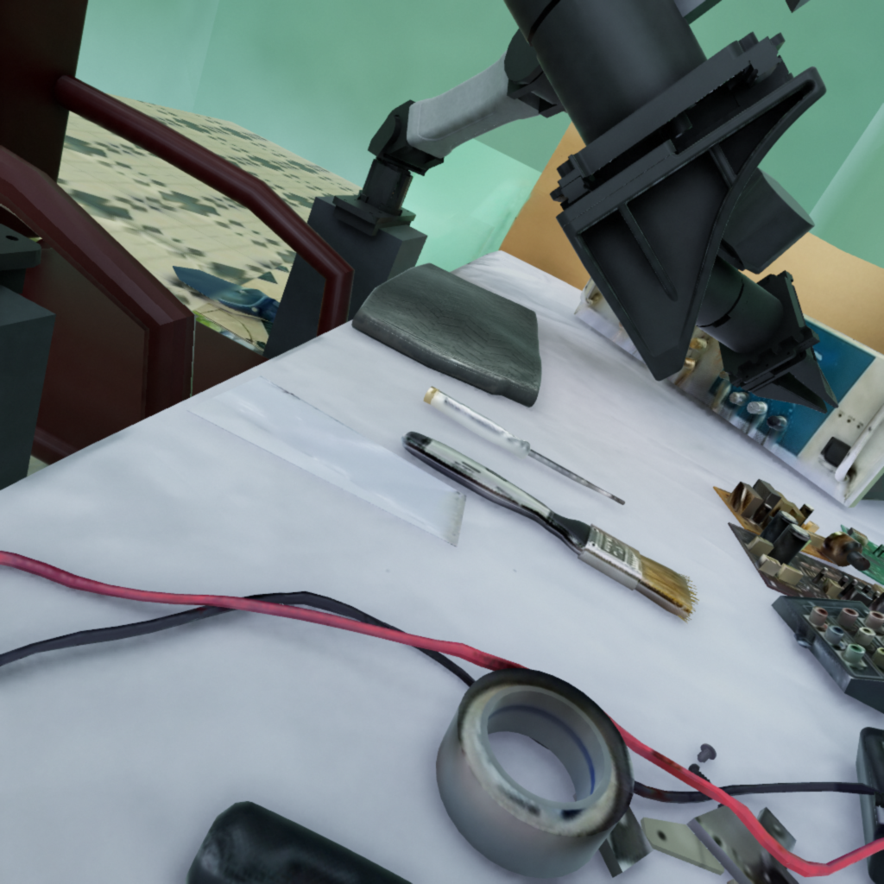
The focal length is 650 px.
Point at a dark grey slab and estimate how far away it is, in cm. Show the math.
Location: (482, 357)
Edges: (373, 289), (542, 367)
Span in pixels = sqrt((542 - 373)^2 + (367 - 289)^2) = 186 px
Real span ≈ 16.5 cm
Distance = focal length * real span / span in pixels = 650 * 16.5 / 186 = 57.7 cm
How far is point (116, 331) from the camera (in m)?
0.775
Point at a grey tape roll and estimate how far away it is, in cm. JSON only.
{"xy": [478, 798], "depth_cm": 17.8}
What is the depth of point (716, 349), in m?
0.782
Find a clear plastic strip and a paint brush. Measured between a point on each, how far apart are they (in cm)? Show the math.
Clear plastic strip: at (261, 426), depth ≈ 32.4 cm
Paint brush: at (598, 554), depth ≈ 34.2 cm
Difference in the image plane ≈ 18.4 cm
Depth difference = 34.2 - 32.4 = 1.8 cm
Total distance = sqrt(difference in the image plane^2 + depth difference^2) = sqrt(18.4^2 + 1.8^2) = 18.5 cm
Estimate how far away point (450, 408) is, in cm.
43.3
